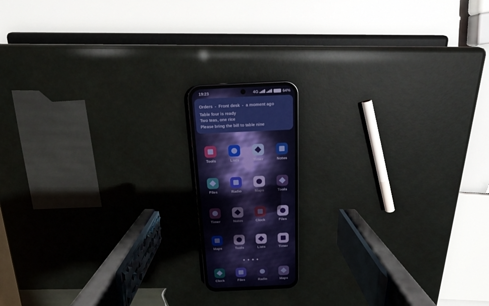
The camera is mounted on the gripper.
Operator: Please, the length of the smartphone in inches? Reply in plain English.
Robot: It's 6.4 inches long.
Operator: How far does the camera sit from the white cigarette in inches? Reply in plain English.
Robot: 8.5 inches, roughly.
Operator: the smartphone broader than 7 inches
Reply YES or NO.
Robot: NO
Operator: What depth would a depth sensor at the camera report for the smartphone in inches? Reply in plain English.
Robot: I'd say 8.6 inches.
